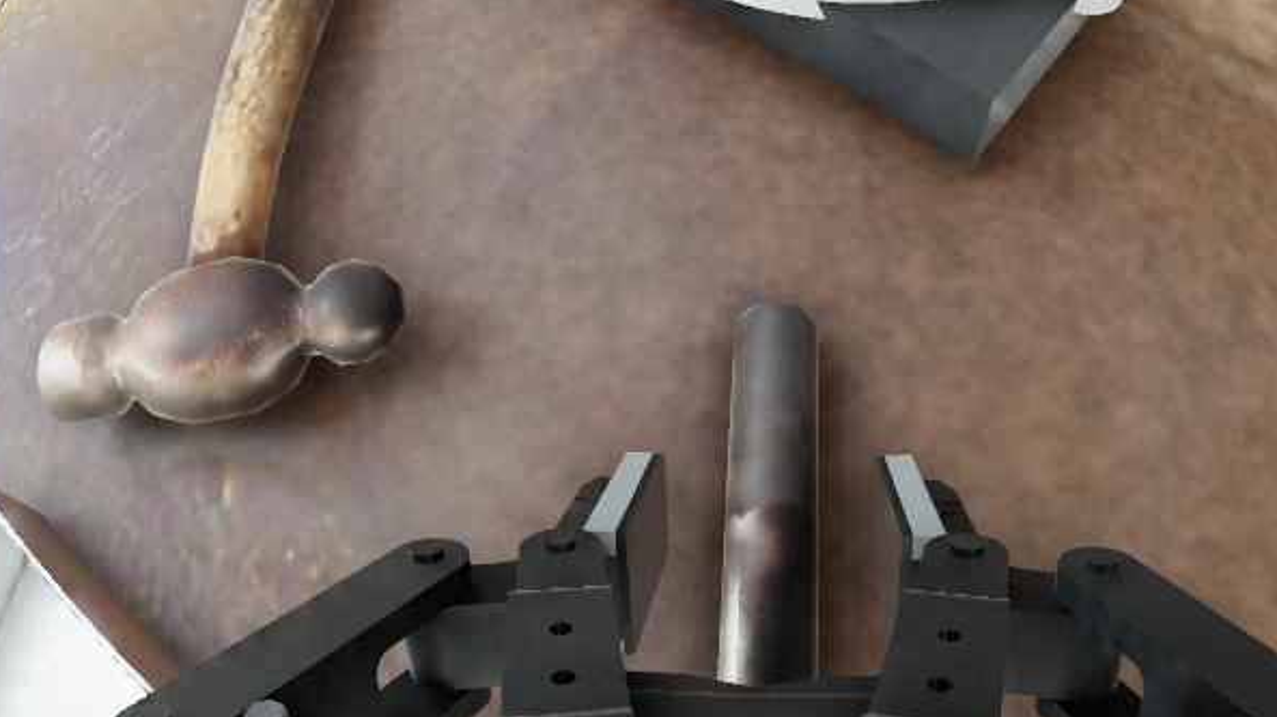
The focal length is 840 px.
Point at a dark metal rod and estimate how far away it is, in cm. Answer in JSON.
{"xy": [776, 515], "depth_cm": 15.5}
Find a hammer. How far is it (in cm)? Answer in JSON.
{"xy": [177, 336], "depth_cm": 15.8}
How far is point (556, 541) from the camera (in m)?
0.11
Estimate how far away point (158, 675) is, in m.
0.14
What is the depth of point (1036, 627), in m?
0.10
